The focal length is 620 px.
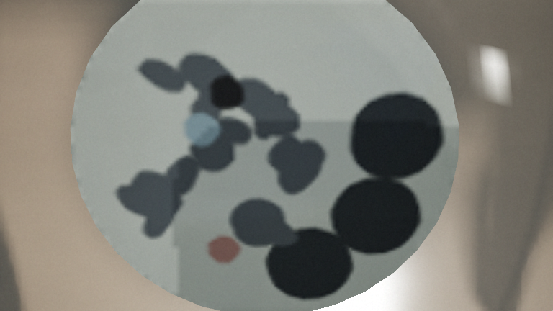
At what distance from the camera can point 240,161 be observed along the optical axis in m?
0.061

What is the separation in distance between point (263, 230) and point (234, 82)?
16 mm

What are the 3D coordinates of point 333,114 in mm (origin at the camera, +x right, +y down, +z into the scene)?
(5, -4, 59)

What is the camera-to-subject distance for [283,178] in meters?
0.062

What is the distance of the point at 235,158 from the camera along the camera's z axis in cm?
6.1

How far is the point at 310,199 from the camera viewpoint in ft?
0.206

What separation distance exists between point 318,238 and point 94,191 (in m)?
0.023

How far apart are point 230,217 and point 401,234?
1.8 centimetres

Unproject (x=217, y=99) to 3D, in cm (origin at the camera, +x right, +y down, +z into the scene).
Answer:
(-0.6, -0.5, 5.9)

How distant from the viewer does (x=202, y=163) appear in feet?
0.201

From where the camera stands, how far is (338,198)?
0.063 m

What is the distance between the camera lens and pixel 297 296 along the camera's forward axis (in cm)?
6.8

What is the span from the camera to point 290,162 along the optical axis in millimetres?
61

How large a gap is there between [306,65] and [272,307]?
0.028 m

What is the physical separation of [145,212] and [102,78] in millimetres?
14

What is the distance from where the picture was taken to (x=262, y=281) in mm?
67

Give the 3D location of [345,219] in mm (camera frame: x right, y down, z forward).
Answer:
(7, 7, 64)
